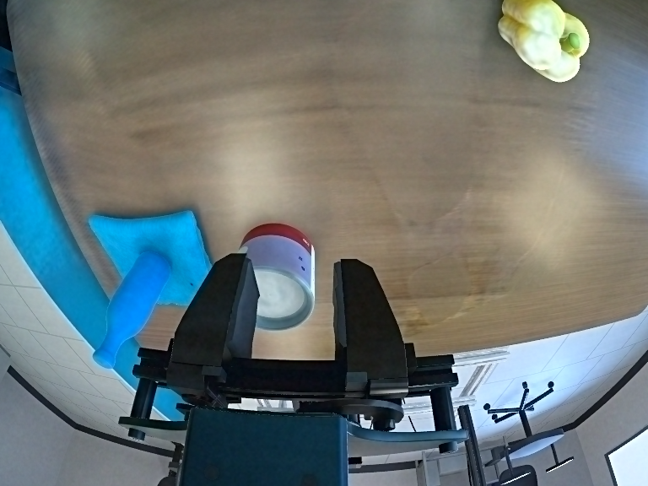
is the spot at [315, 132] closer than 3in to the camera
no

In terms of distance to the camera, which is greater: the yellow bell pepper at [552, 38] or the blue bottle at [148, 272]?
the blue bottle

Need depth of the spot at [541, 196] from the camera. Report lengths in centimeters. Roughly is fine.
23cm

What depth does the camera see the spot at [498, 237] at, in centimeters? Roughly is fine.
25cm

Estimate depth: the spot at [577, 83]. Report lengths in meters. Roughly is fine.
0.17m

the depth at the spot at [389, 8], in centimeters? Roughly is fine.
15cm

